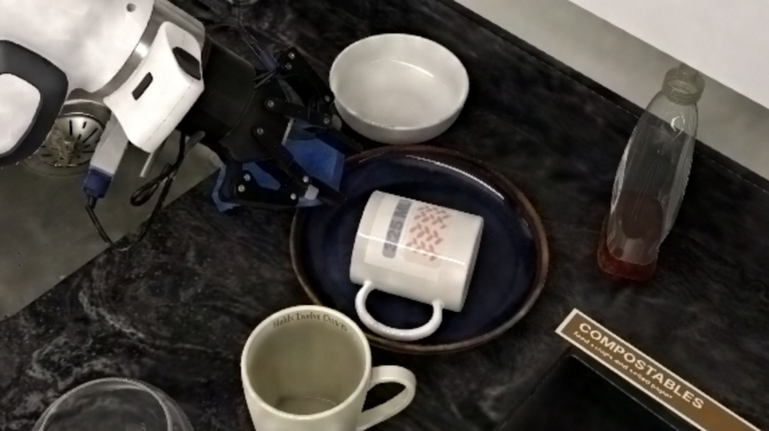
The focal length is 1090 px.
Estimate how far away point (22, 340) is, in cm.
90.1
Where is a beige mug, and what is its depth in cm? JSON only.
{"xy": [311, 350], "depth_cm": 79.2}
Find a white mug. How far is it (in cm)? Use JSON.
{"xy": [393, 241], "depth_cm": 88.5}
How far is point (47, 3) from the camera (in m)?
0.74
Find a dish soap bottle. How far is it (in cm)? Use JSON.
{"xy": [646, 222], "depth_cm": 90.2}
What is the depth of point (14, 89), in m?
0.75
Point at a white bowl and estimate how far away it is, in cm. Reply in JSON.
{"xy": [405, 95], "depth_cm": 111.9}
